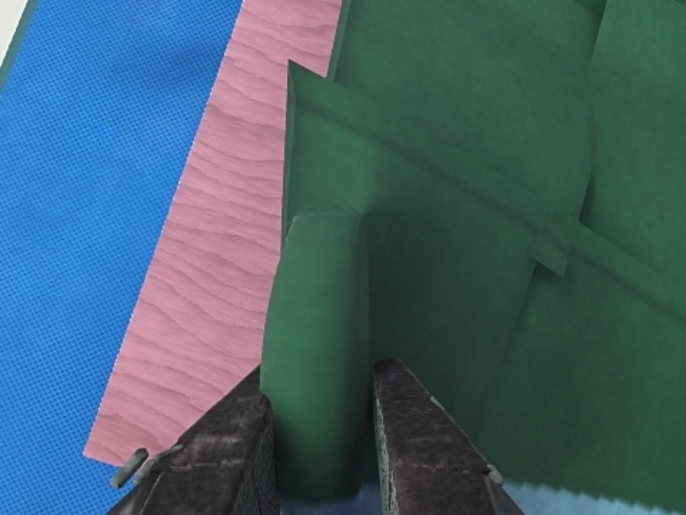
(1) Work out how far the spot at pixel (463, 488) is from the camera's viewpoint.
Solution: 96 millimetres
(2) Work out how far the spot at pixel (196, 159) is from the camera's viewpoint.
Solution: 220 millimetres
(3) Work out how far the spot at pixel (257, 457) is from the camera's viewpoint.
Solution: 106 millimetres
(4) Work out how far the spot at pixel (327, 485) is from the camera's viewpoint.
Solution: 117 millimetres
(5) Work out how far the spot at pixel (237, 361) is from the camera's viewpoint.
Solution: 211 millimetres
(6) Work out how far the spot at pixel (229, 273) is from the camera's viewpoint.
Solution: 215 millimetres
